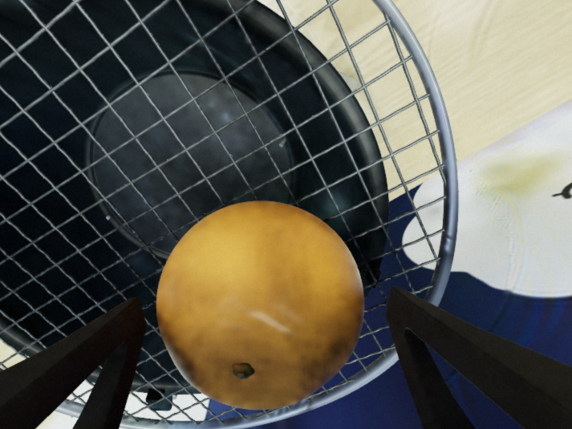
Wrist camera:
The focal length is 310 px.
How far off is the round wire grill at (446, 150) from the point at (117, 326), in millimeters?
127mm
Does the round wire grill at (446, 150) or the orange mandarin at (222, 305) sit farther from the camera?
the round wire grill
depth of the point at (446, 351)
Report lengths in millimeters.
82mm
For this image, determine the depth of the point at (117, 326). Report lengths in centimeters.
9.1cm
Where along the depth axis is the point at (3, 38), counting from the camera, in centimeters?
10.0cm
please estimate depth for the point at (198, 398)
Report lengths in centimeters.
32.8cm
